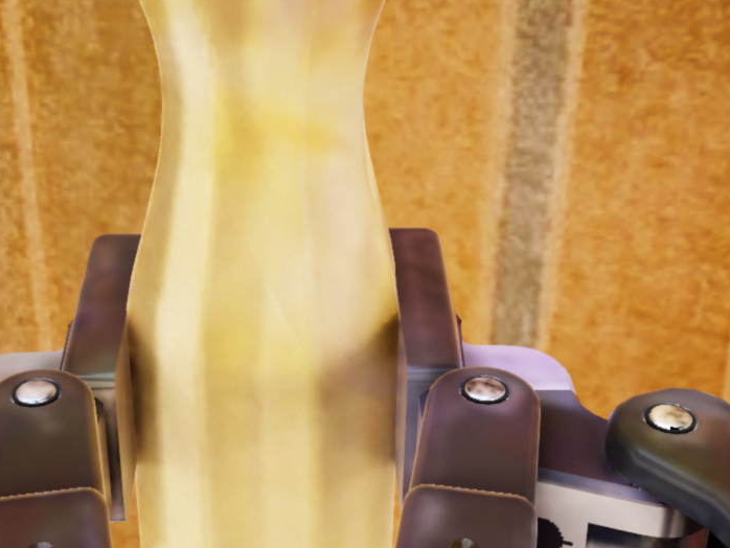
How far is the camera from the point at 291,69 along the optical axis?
133 mm

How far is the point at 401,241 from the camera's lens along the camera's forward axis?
0.556 feet

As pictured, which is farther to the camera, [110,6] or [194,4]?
[110,6]

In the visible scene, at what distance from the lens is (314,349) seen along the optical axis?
14.5cm

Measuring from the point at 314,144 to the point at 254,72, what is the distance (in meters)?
0.01

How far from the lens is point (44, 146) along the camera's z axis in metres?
1.01

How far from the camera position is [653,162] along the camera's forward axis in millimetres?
1056

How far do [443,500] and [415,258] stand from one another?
0.185ft

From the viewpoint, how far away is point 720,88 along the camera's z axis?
3.375 ft

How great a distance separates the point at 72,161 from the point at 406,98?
27.3 centimetres

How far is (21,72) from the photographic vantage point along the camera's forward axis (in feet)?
3.21

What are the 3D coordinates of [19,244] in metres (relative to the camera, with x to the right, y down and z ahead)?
(-0.289, -0.025, 1.050)

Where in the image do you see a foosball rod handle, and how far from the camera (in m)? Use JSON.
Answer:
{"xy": [272, 20], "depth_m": 0.129}

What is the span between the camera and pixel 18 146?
1.01 m

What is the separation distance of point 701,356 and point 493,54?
350 millimetres

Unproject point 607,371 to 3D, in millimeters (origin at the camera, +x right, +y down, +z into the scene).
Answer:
(215, 87, 1155)
